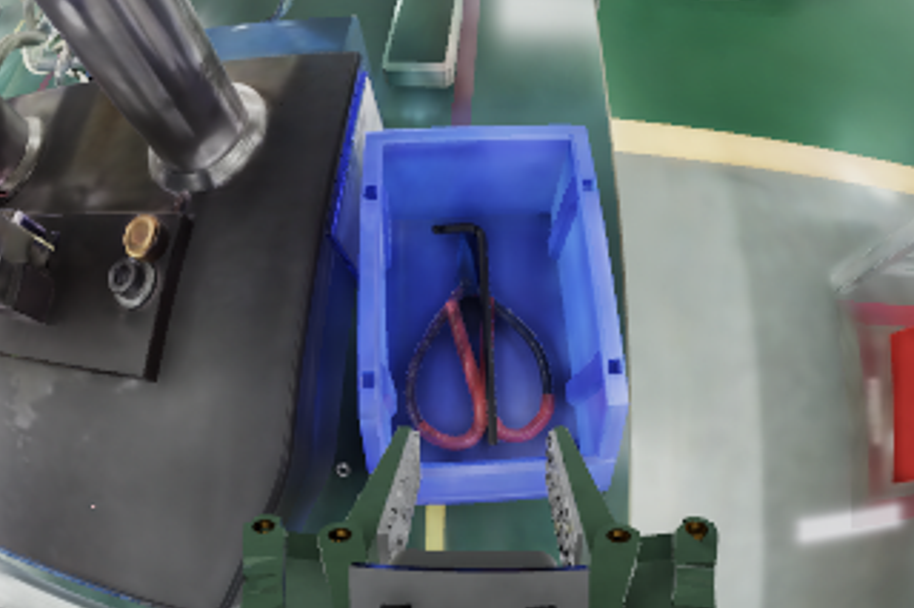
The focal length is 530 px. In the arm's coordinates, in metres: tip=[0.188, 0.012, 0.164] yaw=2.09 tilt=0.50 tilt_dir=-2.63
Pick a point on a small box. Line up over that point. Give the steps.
Small box: pixel (429, 64)
Where the gripper would land: (483, 460)
Gap right in the picture ≈ -0.039 m
Gap up in the picture ≈ 0.256 m
Picture right, in the arm's axes = (cos(yaw), sin(yaw)) = (cos(2.09), sin(2.09)) = (-0.496, 0.868)
Picture up, in the arm's axes = (-sin(yaw), cos(yaw)) = (-0.868, -0.496)
Move = gap right × picture right + gap up × picture up = -0.039 × (-0.496, 0.868) + 0.256 × (-0.868, -0.496) = (-0.203, -0.161) m
Target = tip + move = (0.188, 0.012) + (-0.203, -0.161) = (-0.015, -0.149) m
Length of the move = √((-0.203)² + (-0.161)²) = 0.259 m
Already lined up (within 0.02 m)? 0.259 ≥ 0.02, so no
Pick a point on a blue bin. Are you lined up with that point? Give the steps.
Blue bin: pixel (564, 244)
Where the gripper would land: (483, 460)
Gap right in the picture ≈ 0.045 m
Gap up in the picture ≈ 0.117 m
Picture right, in the arm's axes = (cos(yaw), sin(yaw)) = (cos(2.09), sin(2.09)) = (-0.496, 0.868)
Picture up, in the arm's axes = (-sin(yaw), cos(yaw)) = (-0.868, -0.496)
Move = gap right × picture right + gap up × picture up = 0.045 × (-0.496, 0.868) + 0.117 × (-0.868, -0.496) = (-0.124, -0.019) m
Target = tip + move = (0.188, 0.012) + (-0.124, -0.019) = (0.064, -0.007) m
Length of the move = √((-0.124)² + (-0.019)²) = 0.125 m
Lined up (within 0.02 m)? 0.125 ≥ 0.02, so no
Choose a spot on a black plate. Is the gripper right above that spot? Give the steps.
Black plate: pixel (64, 281)
Where the gripper would land: (483, 460)
Gap right in the picture ≈ -0.222 m
Gap up in the picture ≈ 0.069 m
Picture right, in the arm's axes = (cos(yaw), sin(yaw)) = (cos(2.09), sin(2.09)) = (-0.496, 0.868)
Picture up, in the arm's axes = (-sin(yaw), cos(yaw)) = (-0.868, -0.496)
Move = gap right × picture right + gap up × picture up = -0.222 × (-0.496, 0.868) + 0.069 × (-0.868, -0.496) = (0.050, -0.227) m
Target = tip + move = (0.188, 0.012) + (0.050, -0.227) = (0.238, -0.215) m
Length of the move = √(0.050² + (-0.227)²) = 0.232 m
Lined up (within 0.02 m)? 0.232 ≥ 0.02, so no
